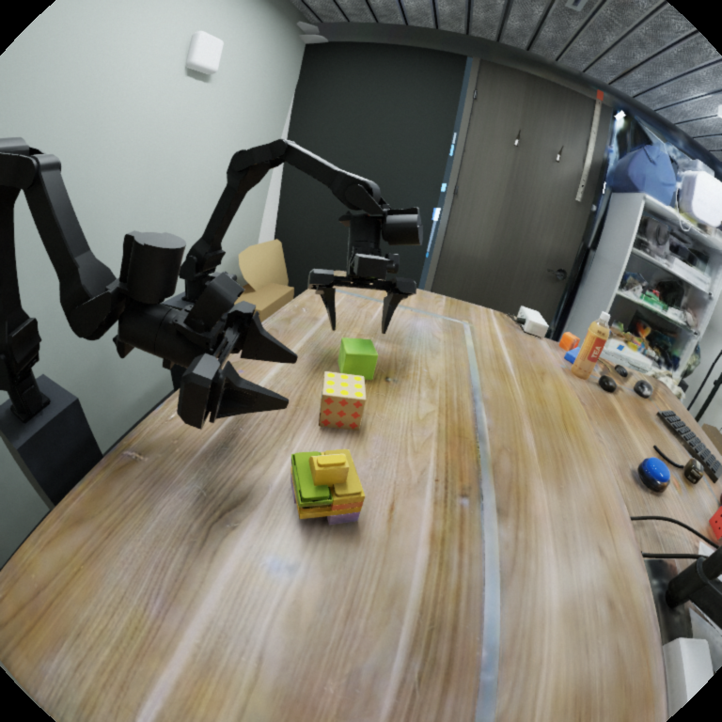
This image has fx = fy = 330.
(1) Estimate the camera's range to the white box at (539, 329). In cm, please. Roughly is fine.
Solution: 89cm
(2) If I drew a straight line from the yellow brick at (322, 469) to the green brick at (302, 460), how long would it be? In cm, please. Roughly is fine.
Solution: 4cm
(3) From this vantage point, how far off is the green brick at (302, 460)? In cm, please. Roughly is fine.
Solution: 32cm
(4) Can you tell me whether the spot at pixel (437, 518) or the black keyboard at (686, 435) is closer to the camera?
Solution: the spot at pixel (437, 518)
